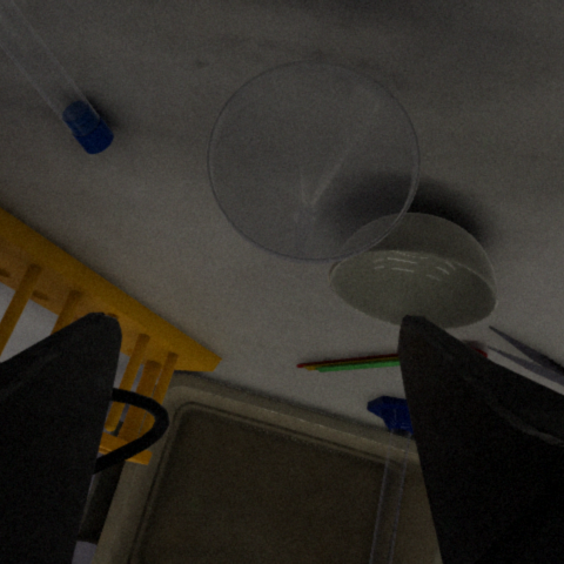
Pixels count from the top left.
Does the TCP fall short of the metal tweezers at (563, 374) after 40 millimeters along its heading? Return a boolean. true
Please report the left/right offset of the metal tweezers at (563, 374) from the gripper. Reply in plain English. Should be 165 millimeters right.
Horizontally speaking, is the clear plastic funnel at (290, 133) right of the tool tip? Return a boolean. true
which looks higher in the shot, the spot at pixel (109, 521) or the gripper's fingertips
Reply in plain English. In the shot, the gripper's fingertips appear higher than the spot at pixel (109, 521).
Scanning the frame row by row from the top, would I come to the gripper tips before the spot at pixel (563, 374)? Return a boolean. True.
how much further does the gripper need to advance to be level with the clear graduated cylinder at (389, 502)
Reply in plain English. 41 millimeters.
